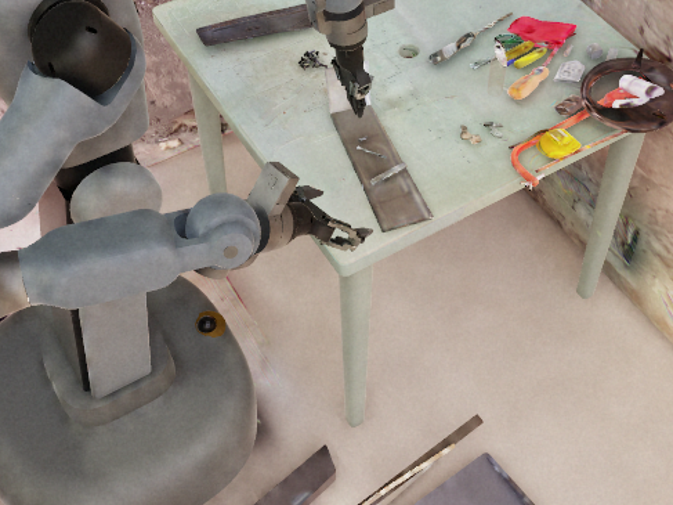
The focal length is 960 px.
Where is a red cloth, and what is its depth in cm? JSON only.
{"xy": [538, 36], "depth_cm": 199.8}
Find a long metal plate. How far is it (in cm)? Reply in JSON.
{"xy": [250, 22], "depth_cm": 204.0}
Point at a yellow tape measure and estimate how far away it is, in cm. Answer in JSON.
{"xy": [558, 145], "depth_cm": 178.5}
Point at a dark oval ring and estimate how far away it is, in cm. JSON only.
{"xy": [654, 116], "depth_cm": 182.6}
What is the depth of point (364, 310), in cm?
186.9
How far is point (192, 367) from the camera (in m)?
1.987
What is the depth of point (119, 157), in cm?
151.7
